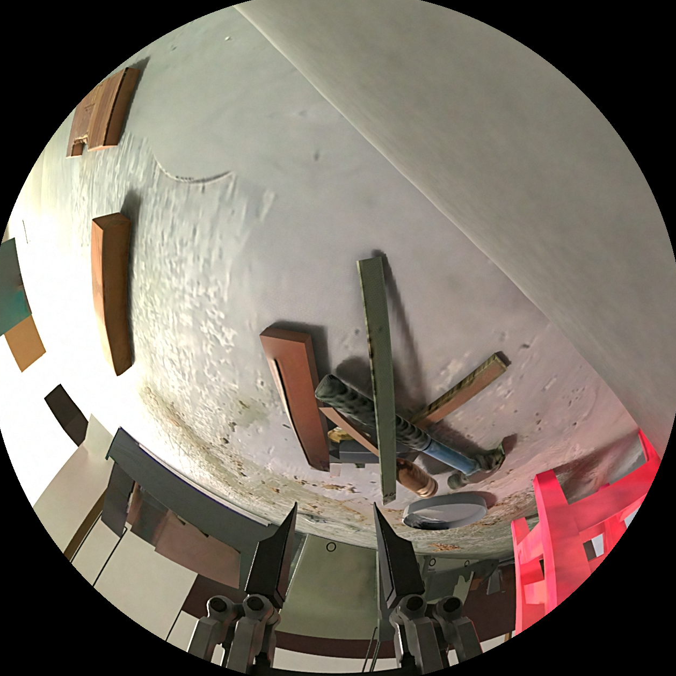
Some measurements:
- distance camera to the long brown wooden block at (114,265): 0.22 m
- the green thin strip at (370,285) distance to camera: 0.18 m
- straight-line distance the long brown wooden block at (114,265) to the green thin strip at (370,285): 0.34 m
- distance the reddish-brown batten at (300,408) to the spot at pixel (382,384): 0.11 m
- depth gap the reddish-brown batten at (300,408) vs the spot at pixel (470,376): 0.05 m
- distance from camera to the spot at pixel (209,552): 0.63 m
